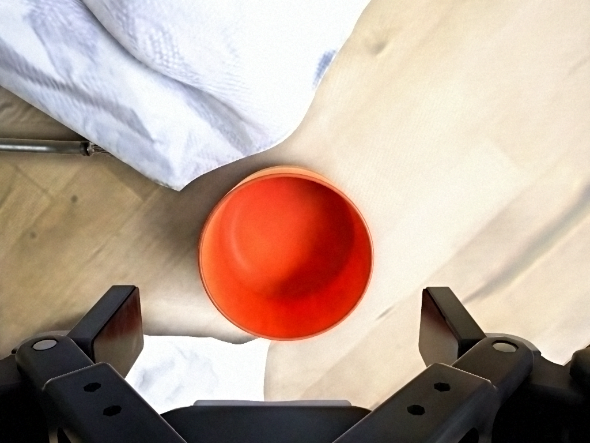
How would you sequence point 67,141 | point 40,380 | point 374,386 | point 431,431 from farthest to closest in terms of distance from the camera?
1. point 374,386
2. point 67,141
3. point 40,380
4. point 431,431

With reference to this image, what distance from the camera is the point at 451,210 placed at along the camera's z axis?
0.27 m

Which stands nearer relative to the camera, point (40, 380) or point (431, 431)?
point (431, 431)

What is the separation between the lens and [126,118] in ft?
0.66

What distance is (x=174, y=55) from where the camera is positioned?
0.547 ft

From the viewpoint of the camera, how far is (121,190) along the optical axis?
264 millimetres

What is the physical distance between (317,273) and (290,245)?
0.066 feet

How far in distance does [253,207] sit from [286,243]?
25 millimetres

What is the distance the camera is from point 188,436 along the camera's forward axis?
8.8 centimetres

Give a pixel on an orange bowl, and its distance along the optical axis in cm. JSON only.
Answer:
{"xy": [302, 266], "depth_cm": 26.8}

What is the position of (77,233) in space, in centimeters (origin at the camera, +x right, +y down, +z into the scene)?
(-11.1, 0.6, 26.9)

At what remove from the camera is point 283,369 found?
0.29 meters

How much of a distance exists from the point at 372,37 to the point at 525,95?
3.11 inches

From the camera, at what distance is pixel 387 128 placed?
0.844ft

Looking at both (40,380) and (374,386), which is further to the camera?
(374,386)

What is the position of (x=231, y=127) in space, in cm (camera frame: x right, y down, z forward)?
(-2.4, -3.7, 20.5)

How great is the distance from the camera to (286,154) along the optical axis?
260mm

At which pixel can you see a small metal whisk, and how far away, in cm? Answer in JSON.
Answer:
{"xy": [65, 146], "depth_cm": 24.6}

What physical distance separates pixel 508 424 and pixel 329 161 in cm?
16.8
